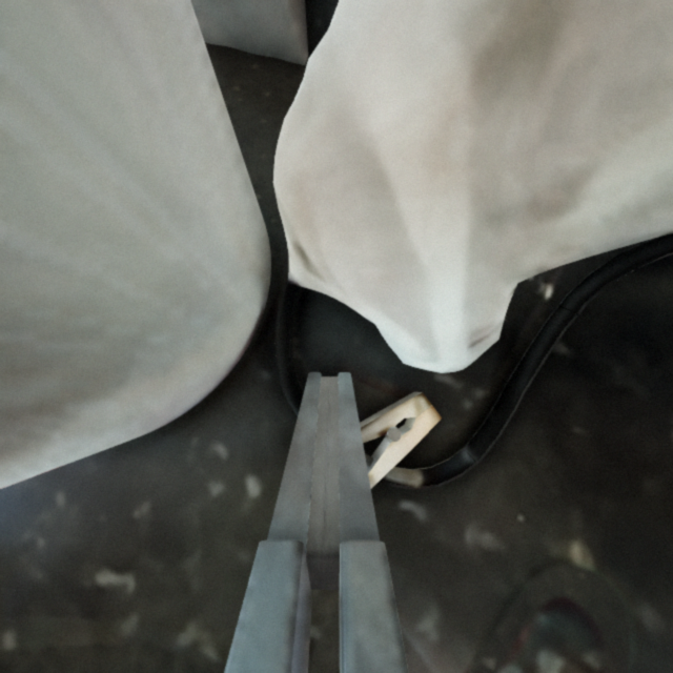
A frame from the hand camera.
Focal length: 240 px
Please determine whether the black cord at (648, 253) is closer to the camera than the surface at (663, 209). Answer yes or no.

no

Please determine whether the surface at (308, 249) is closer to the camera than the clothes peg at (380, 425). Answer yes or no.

yes

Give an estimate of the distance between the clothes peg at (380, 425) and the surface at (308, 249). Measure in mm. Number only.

68

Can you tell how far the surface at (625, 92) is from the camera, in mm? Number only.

28

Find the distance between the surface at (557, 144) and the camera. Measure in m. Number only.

0.033

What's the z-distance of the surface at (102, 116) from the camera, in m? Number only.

0.028

